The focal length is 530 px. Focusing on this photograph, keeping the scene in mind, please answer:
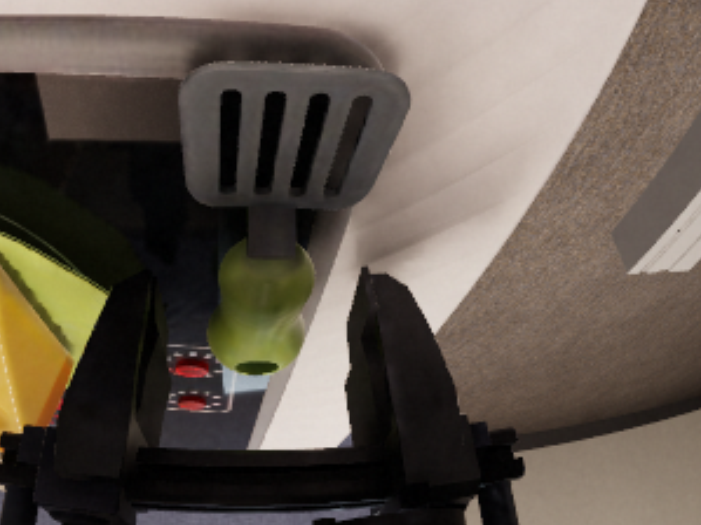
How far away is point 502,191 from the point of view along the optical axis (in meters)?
0.114

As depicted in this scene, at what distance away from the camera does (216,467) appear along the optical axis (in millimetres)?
89

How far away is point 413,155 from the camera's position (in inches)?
4.00

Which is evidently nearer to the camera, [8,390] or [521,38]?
[521,38]

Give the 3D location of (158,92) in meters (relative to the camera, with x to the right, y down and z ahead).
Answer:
(-0.030, -0.026, 0.076)

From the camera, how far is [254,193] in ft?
0.303

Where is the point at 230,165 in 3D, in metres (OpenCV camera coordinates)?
(-0.021, -0.017, 0.092)

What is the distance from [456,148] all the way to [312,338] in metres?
0.085

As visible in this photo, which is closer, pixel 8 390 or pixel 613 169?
pixel 8 390

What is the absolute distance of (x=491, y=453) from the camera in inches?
3.95

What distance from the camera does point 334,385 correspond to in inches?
8.00

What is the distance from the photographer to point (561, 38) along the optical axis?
82 mm

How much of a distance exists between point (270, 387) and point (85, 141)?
0.411ft

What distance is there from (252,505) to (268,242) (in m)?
0.048

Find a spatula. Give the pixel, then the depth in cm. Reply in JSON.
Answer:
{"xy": [254, 319], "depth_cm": 10.3}

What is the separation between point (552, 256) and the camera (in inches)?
49.67

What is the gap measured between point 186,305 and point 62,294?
32mm

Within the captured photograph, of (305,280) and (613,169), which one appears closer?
(305,280)
